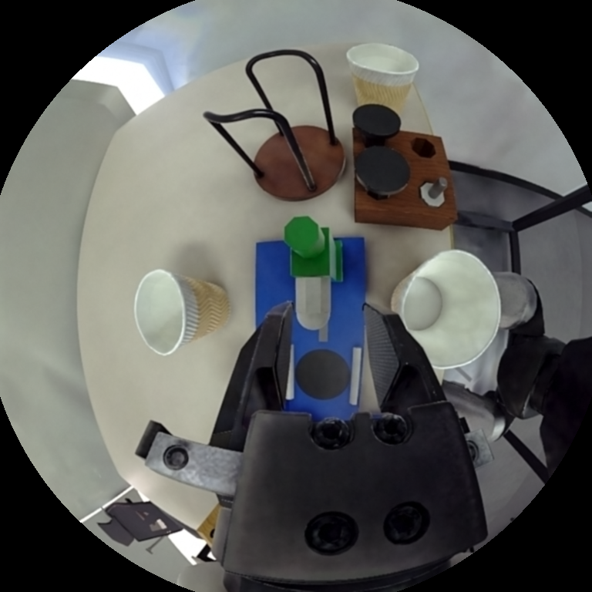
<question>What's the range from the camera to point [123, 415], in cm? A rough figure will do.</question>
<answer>I'd say 31 centimeters.</answer>
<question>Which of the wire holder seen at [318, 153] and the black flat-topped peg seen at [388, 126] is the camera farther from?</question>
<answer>The wire holder is further.</answer>
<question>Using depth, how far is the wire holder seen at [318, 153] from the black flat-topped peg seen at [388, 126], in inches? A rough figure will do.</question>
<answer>I get 4 inches.</answer>
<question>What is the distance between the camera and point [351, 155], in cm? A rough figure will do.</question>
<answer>Somewhere near 20 centimeters.</answer>
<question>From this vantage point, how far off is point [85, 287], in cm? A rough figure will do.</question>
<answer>It's about 34 centimeters away.</answer>
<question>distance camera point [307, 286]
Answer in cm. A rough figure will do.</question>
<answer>Estimated at 13 centimeters.</answer>
